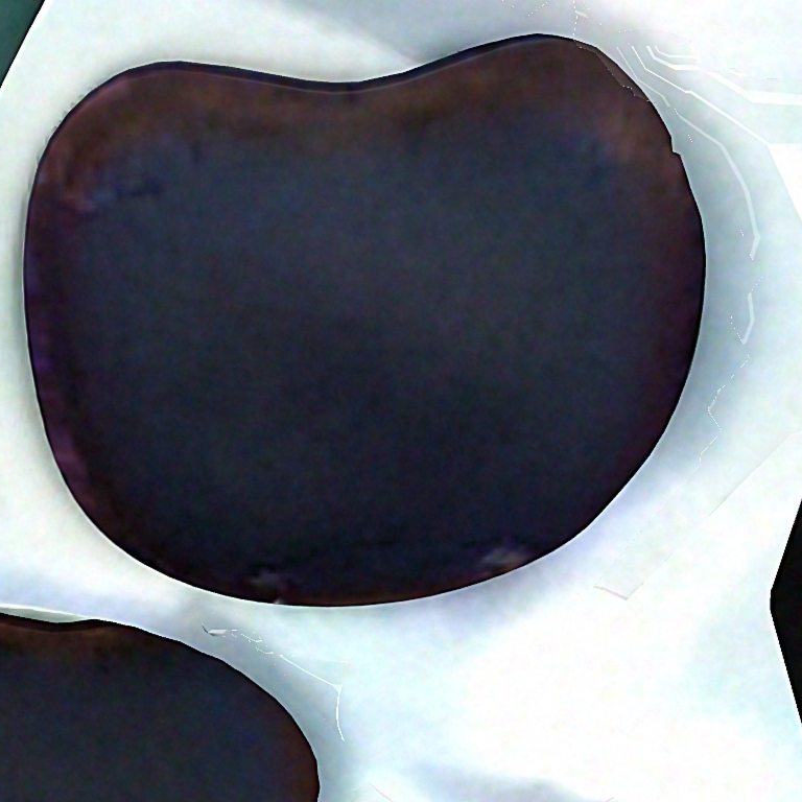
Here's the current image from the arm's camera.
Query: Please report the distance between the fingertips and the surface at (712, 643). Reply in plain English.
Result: Something like 0.095 m.
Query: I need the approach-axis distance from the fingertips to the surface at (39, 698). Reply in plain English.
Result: It's 0.042 m.
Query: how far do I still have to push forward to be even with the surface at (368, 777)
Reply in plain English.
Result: Estimated 0.038 m.
